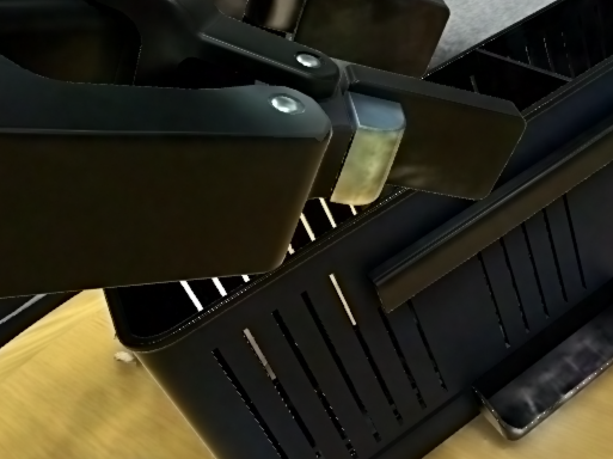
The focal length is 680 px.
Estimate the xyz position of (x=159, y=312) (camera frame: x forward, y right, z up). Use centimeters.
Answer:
(26.1, -5.2, -2.9)

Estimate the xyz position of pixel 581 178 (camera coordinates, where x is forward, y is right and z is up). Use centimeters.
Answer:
(23.1, 9.7, 1.8)

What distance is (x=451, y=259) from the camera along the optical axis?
0.727 feet

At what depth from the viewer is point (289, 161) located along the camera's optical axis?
95 mm

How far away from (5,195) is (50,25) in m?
0.037

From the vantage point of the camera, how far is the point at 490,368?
263 mm

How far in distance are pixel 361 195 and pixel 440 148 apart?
21 mm

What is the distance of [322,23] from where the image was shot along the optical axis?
6.55 inches

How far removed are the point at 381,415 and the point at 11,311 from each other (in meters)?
1.477

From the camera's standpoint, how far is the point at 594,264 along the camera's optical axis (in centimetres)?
26.4

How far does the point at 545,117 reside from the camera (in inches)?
8.72

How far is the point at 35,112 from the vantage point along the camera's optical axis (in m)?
0.081

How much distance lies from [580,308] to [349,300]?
0.110 meters

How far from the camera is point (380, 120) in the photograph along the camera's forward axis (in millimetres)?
114

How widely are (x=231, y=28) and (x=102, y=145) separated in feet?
0.135

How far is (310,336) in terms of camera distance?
221 millimetres

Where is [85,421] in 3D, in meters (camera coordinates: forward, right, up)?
(0.360, -0.105, -0.091)
